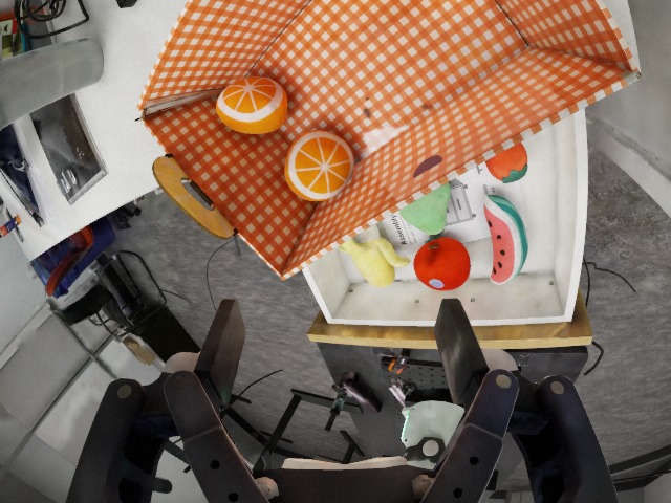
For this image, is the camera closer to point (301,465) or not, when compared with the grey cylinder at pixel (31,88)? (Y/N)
Y
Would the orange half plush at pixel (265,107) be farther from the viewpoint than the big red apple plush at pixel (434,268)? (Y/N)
N
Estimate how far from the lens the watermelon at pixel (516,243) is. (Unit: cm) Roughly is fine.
35 cm
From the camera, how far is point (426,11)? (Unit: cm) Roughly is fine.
16 cm
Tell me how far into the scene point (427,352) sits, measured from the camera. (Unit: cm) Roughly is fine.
59 cm
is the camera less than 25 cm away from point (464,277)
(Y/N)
N
